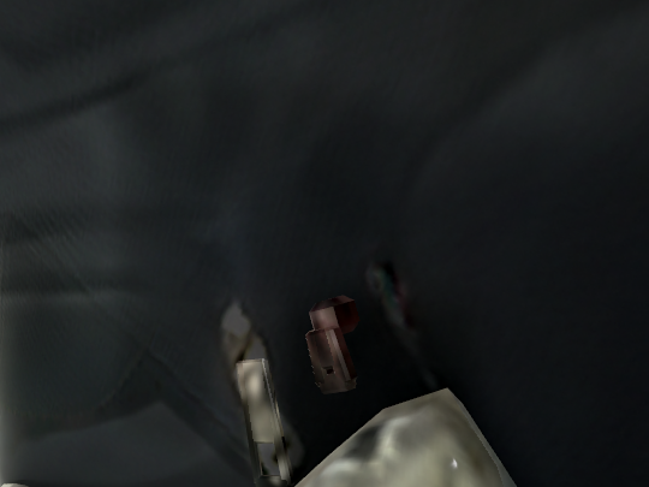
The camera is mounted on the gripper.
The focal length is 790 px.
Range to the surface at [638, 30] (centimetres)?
8
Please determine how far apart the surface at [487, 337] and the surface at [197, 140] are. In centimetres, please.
6
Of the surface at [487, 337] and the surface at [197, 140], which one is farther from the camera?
surface at [197, 140]
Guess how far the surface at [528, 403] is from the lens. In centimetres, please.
10
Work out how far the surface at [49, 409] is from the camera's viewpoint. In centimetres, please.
17
